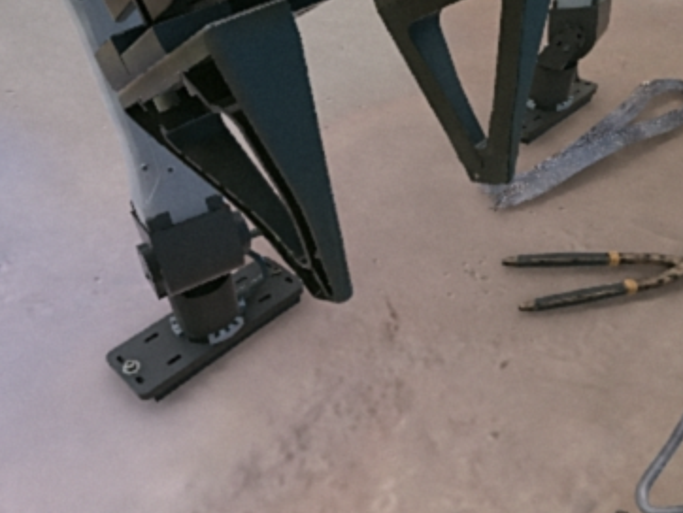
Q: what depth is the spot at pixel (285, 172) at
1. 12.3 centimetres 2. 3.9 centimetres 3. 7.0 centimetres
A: 1
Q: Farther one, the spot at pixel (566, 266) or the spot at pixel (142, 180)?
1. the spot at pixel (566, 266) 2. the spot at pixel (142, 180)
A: 1
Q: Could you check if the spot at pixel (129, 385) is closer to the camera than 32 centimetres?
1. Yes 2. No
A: 2
